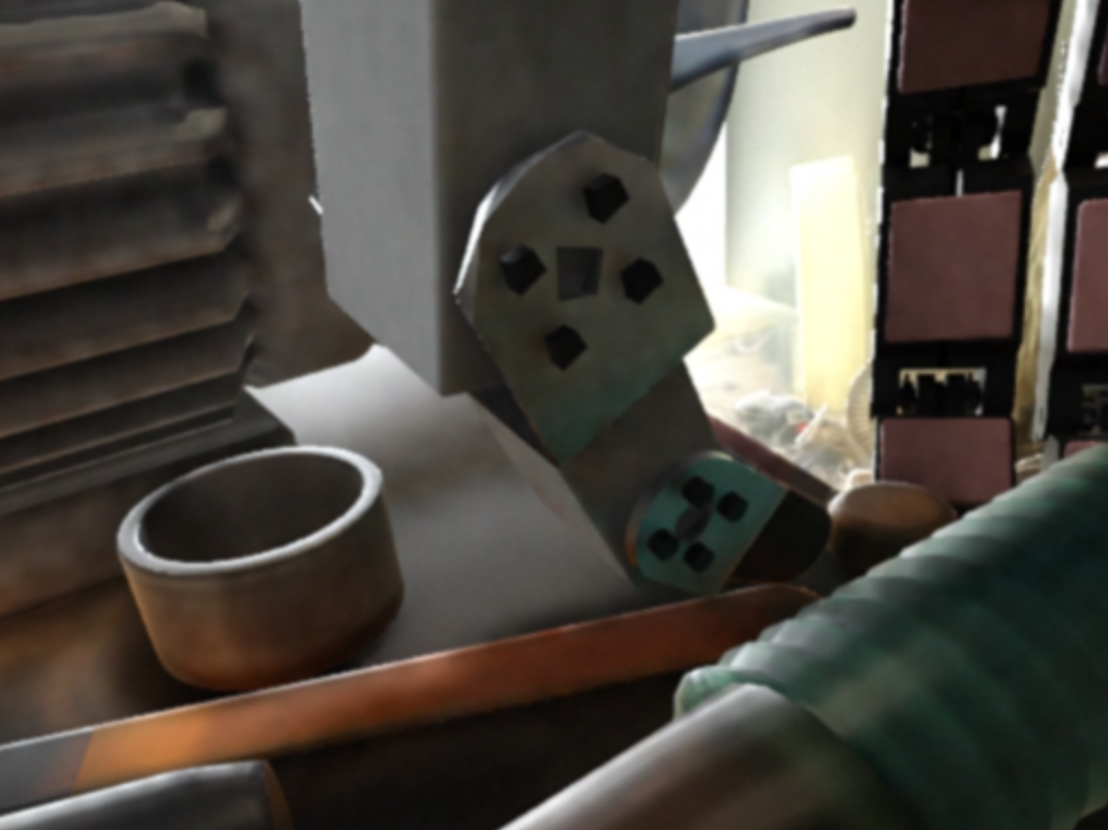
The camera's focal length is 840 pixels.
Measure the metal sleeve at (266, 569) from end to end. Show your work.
Actual size ≈ 4.5 cm
Opposite edges: (137, 601), (392, 538)
Size in pixels = √((392 - 137)² + (601 - 538)²) = 263 px
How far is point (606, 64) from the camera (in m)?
0.074
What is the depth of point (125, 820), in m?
0.090
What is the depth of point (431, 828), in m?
0.116
